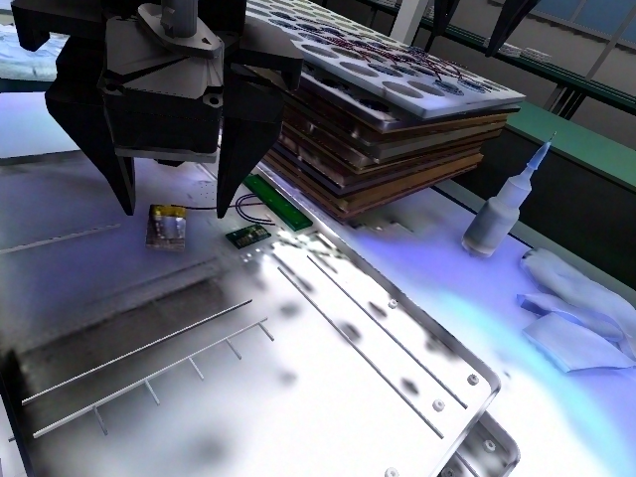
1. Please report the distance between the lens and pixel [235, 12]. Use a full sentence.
Along the camera's viewing axis, pixel [235, 12] is 15.0 centimeters out.
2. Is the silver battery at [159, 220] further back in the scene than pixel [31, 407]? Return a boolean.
true
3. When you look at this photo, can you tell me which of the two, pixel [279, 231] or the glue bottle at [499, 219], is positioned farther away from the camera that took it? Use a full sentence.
Ranking pixel [279, 231] and the glue bottle at [499, 219] by depth, the farther comes out as the glue bottle at [499, 219].
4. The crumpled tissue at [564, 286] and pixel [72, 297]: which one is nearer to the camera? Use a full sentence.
Weighing the crumpled tissue at [564, 286] against pixel [72, 297] for camera distance, the nearer is pixel [72, 297].
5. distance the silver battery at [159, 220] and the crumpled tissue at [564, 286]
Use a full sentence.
The vector from the silver battery at [159, 220] to the crumpled tissue at [564, 286] has a length of 31.9 centimeters.
